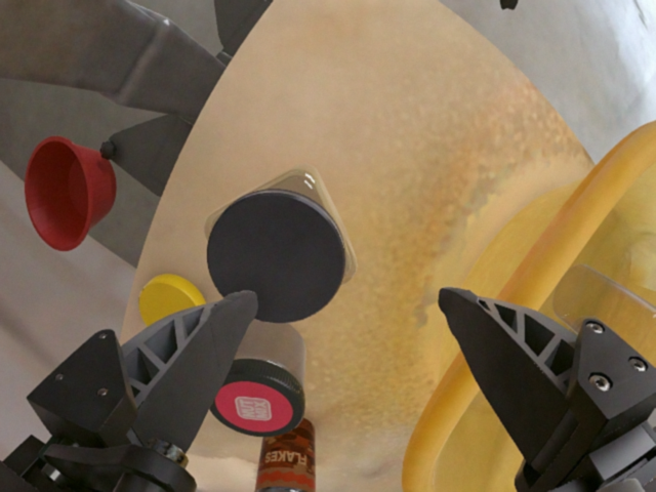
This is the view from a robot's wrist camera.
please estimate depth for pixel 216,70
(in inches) Approximately 16.4in
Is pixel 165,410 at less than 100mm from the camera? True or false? True
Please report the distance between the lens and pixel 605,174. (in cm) Approximately 9.7cm
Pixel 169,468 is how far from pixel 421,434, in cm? Approximately 16.5cm
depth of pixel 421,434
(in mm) Approximately 144mm
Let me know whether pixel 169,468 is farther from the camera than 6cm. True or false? False
